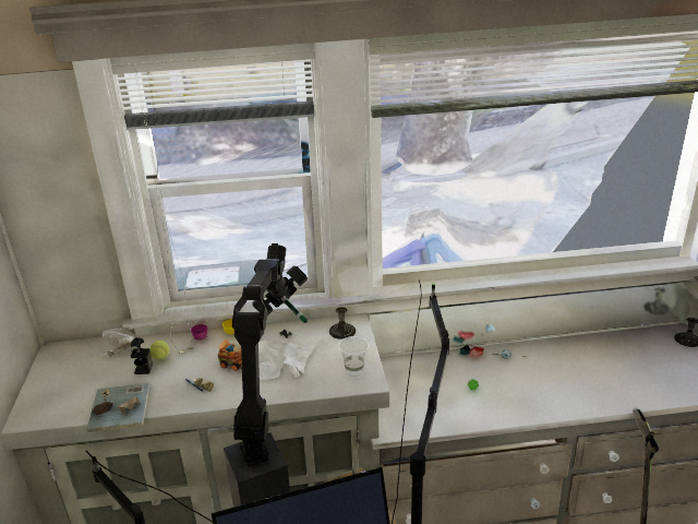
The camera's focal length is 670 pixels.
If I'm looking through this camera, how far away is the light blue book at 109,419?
Approximately 1.96 m
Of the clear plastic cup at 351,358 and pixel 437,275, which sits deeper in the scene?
Pixel 437,275
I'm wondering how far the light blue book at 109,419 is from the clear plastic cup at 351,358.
Approximately 0.74 m
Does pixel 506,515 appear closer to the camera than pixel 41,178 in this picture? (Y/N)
N
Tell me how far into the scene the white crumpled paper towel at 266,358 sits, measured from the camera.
Approximately 2.20 m
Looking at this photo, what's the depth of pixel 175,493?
Approximately 2.18 m
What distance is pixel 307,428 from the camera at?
Approximately 2.11 m
